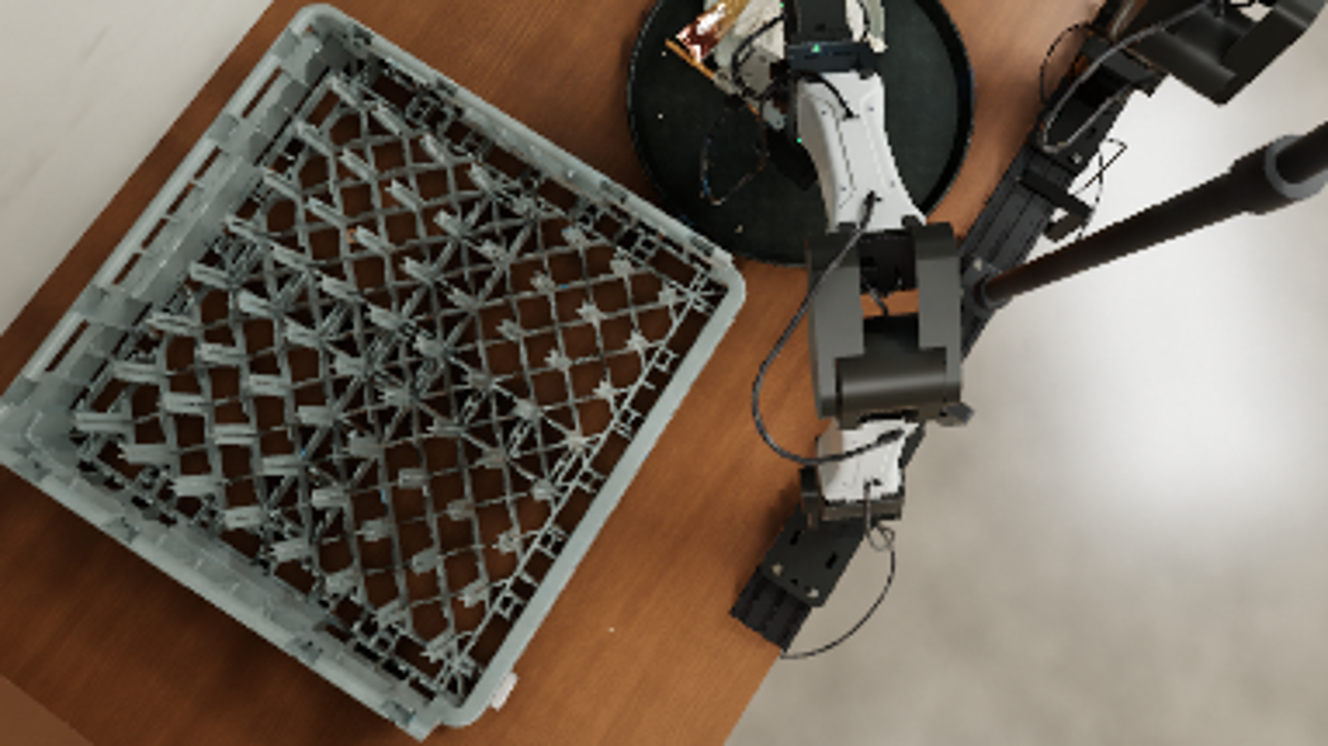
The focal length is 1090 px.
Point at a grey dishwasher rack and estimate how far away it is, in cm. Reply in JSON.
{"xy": [36, 445], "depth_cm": 97.5}
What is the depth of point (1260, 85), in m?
1.96
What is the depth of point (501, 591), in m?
1.03
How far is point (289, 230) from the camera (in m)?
1.06
